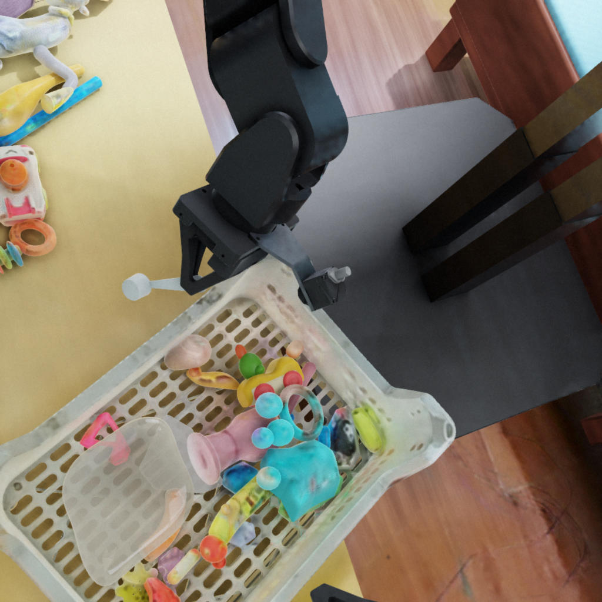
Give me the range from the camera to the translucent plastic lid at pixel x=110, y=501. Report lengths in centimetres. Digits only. 66.7
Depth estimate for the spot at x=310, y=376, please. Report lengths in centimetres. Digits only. 78.4
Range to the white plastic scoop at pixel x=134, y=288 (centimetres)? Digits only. 62.1
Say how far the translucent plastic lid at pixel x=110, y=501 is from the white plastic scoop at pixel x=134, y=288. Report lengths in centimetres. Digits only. 21.2
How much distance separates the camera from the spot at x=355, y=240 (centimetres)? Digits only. 120.4
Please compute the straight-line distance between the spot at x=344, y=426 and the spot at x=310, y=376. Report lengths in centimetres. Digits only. 6.8
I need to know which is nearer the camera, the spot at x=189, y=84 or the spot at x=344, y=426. spot at x=344, y=426
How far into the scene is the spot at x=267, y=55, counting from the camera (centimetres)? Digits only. 46.6
